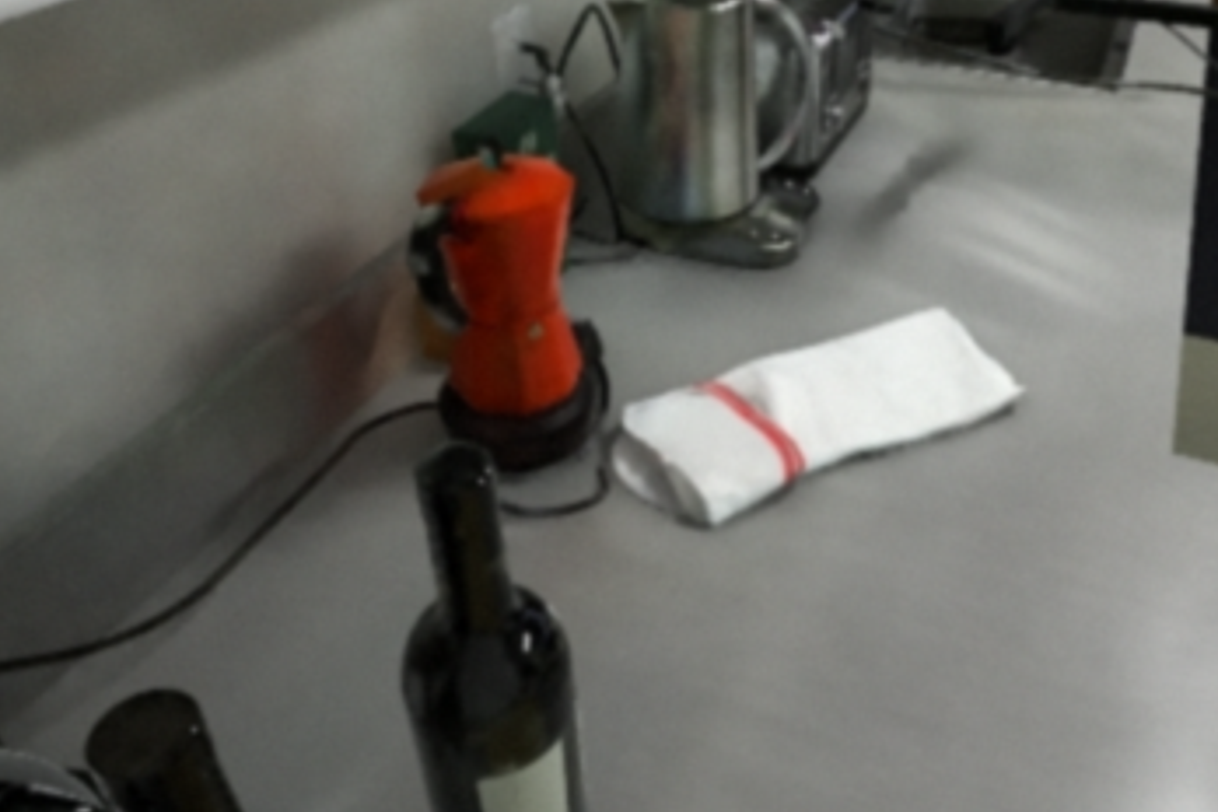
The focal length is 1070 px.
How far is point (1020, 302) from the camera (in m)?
1.067
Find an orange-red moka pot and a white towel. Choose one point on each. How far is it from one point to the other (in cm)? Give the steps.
Orange-red moka pot: pixel (516, 239), depth ≈ 74.2 cm
White towel: pixel (834, 414), depth ≈ 89.2 cm
Offset in the image plane ≈ 26.8 cm
Depth offset = 89.2 - 74.2 = 15.0 cm
Distance = √(offset in the image plane² + depth offset²) = √(26.8² + 15.0²) = 30.7 cm
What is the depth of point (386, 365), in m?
0.925
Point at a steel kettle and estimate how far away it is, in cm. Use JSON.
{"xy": [701, 127], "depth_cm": 105.8}
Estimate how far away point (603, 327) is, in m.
1.012
